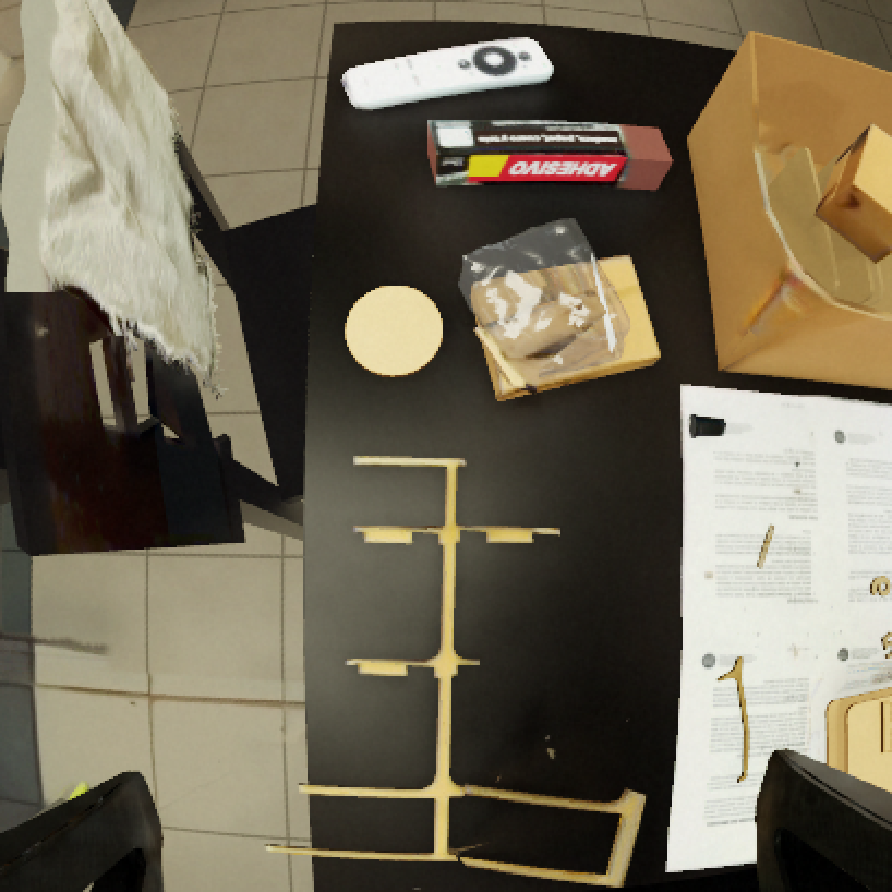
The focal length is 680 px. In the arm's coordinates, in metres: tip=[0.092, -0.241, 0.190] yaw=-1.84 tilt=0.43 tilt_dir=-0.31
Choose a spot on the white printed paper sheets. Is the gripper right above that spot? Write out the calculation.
White printed paper sheets: at (786, 463)
Going straight down, the gripper lands at: (434, 641)
Error right in the image ~ 0.219 m
Error up in the image ~ 0.096 m
Image right, in the arm's axes = (cos(yaw), sin(yaw)) = (cos(-1.84), sin(-1.84)) = (-0.266, -0.964)
Image up, in the arm's axes = (-sin(yaw), cos(yaw)) = (0.964, -0.266)
Move = error right * image right + error up * image up = 0.219 * (-0.266, -0.964) + 0.096 * (0.964, -0.266) = (0.034, -0.237) m
New position = tip + move = (0.092, -0.241) + (0.034, -0.237) = (0.126, -0.478) m
Length of the move = sqrt(0.034**2 + (-0.237)**2) = 0.239 m
Lined up (within 0.02 m)? 0.239 >= 0.02, so no
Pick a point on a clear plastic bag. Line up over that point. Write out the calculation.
Clear plastic bag: at (526, 328)
Going straight down, the gripper lands at: (434, 641)
Error right in the image ~ 0.049 m
Error up in the image ~ 0.155 m
Image right, in the arm's axes = (cos(yaw), sin(yaw)) = (cos(-1.84), sin(-1.84)) = (-0.266, -0.964)
Image up, in the arm's axes = (-sin(yaw), cos(yaw)) = (0.964, -0.266)
Move = error right * image right + error up * image up = 0.049 * (-0.266, -0.964) + 0.155 * (0.964, -0.266) = (0.136, -0.088) m
New position = tip + move = (0.092, -0.241) + (0.136, -0.088) = (0.228, -0.329) m
Length of the move = sqrt(0.136**2 + (-0.088)**2) = 0.162 m
Already lined up (within 0.02 m)? 0.162 >= 0.02, so no
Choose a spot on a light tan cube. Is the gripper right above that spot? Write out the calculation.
Light tan cube: at (869, 179)
Going straight down, the gripper lands at: (434, 641)
Error right in the image ~ 0.236 m
Error up in the image ~ 0.232 m
Image right, in the arm's axes = (cos(yaw), sin(yaw)) = (cos(-1.84), sin(-1.84)) = (-0.266, -0.964)
Image up, in the arm's axes = (-sin(yaw), cos(yaw)) = (0.964, -0.266)
Move = error right * image right + error up * image up = 0.236 * (-0.266, -0.964) + 0.232 * (0.964, -0.266) = (0.161, -0.289) m
New position = tip + move = (0.092, -0.241) + (0.161, -0.289) = (0.253, -0.530) m
Length of the move = sqrt(0.161**2 + (-0.289)**2) = 0.331 m
Lined up (within 0.02 m)? 0.331 >= 0.02, so no
